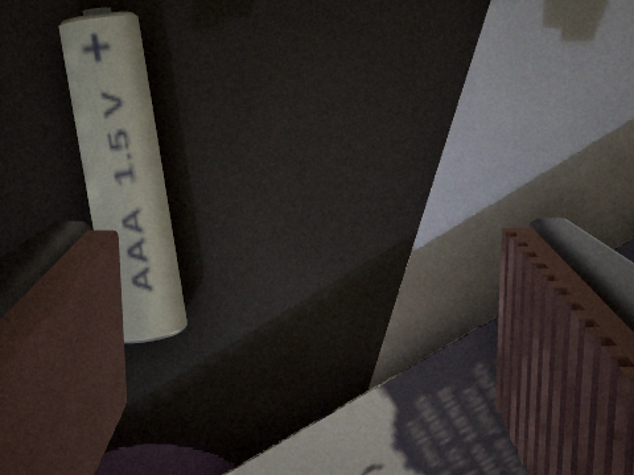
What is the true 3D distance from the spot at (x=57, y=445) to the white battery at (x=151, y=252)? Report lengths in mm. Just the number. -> 57
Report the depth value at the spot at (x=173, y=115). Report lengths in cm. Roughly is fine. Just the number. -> 14
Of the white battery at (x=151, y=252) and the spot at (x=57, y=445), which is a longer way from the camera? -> white battery at (x=151, y=252)
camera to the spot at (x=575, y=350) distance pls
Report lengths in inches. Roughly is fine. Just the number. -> 3
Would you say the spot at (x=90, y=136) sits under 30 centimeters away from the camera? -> Yes
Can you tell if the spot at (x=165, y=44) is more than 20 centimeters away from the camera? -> No
